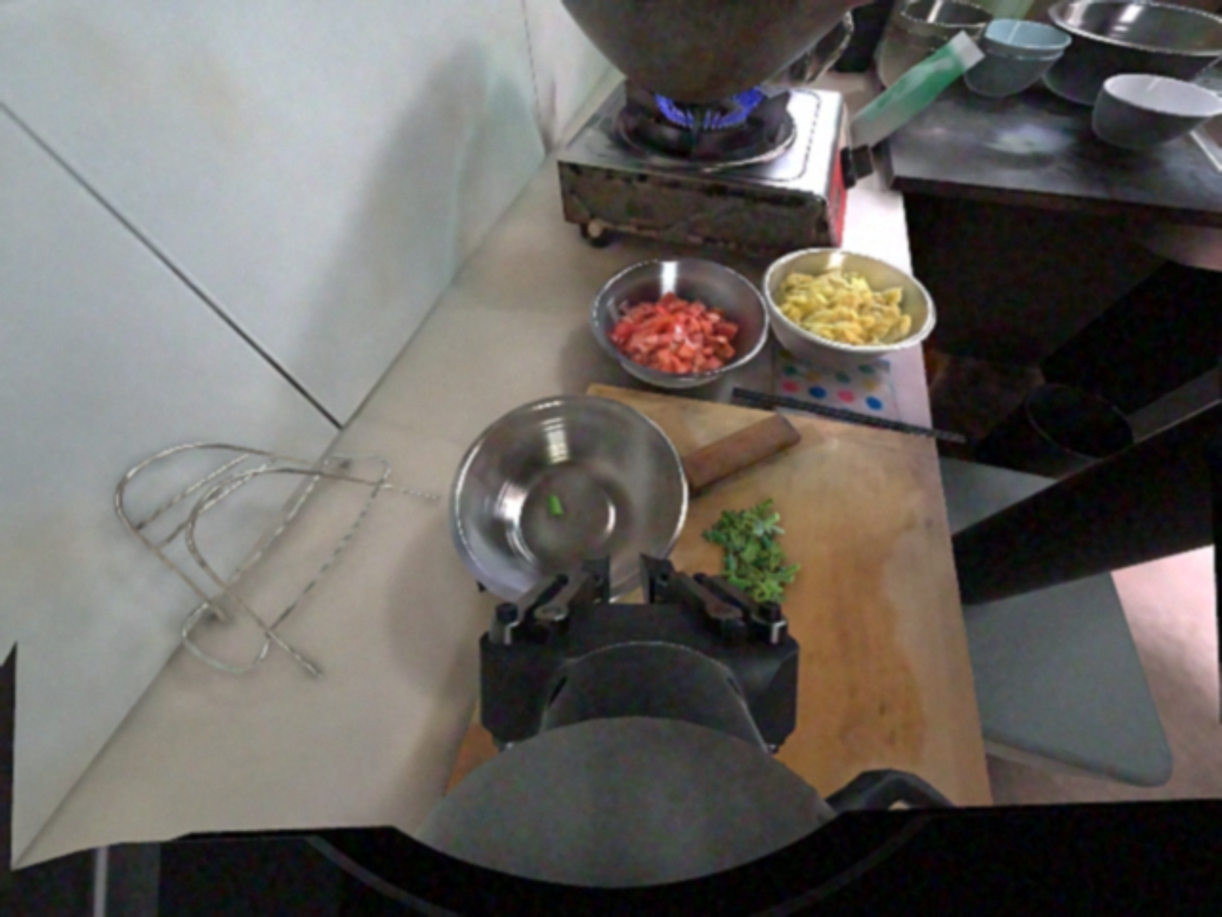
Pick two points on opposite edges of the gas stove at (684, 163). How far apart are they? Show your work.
Real span ≈ 37.3 cm
Edges: (561, 151), (857, 180)
Span in the image = sqrt((857 - 561)^2 + (180 - 151)^2) = 297 px
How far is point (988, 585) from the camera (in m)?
0.698
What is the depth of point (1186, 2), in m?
0.757
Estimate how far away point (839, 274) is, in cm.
44.5
